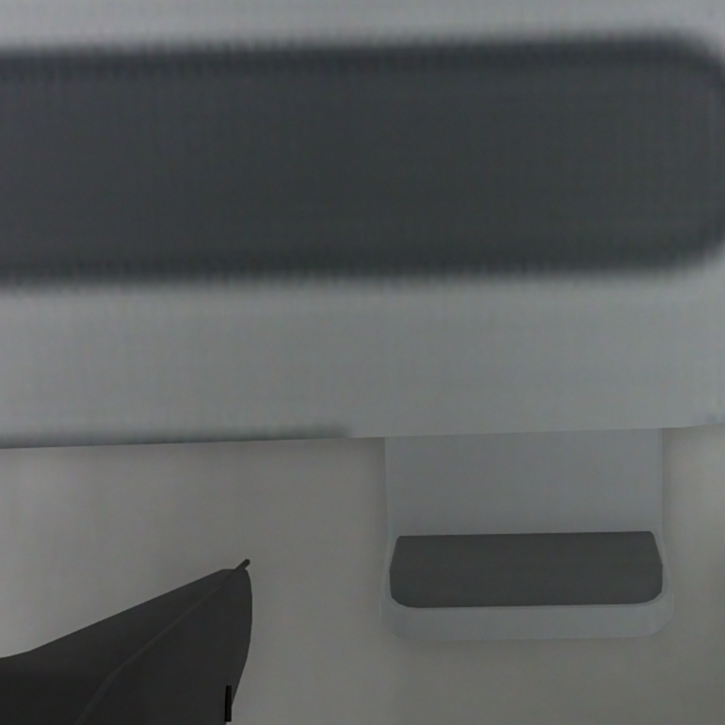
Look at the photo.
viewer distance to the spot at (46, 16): 0.105 m
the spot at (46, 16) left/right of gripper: left
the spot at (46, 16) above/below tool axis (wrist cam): 0.046 m up
